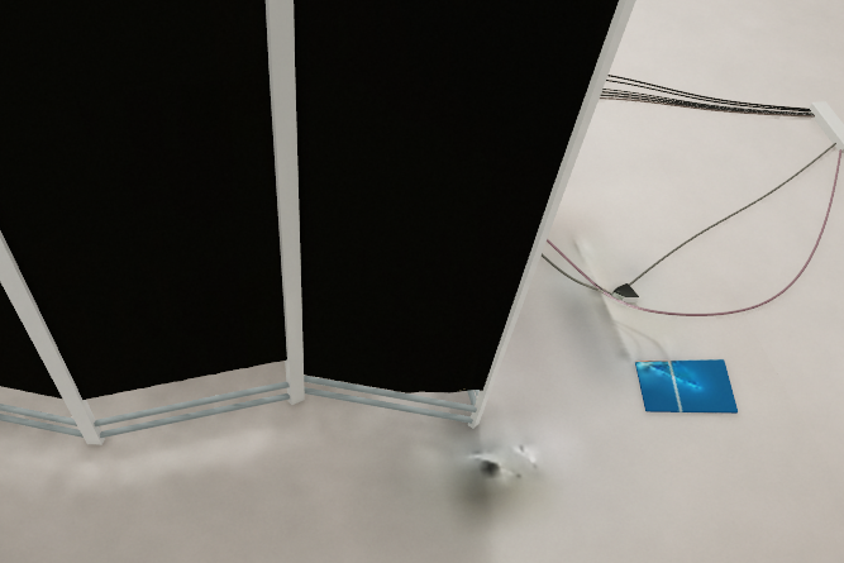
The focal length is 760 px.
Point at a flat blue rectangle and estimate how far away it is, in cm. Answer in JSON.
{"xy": [658, 377], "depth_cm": 214.6}
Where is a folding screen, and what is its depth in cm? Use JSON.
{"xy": [279, 13], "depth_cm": 111.2}
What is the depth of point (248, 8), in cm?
109.7
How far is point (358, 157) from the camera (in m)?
1.33
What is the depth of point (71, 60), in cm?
109.1
